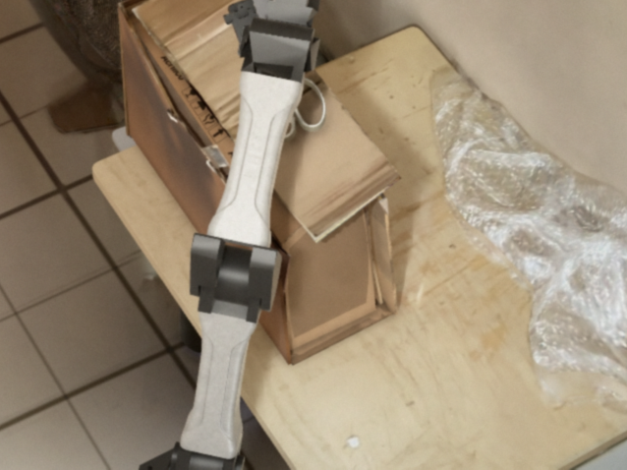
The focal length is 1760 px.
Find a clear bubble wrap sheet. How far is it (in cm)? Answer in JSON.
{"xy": [527, 197], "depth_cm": 242.1}
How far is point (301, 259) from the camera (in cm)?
212.0
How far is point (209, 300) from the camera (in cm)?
191.4
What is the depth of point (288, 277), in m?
2.136
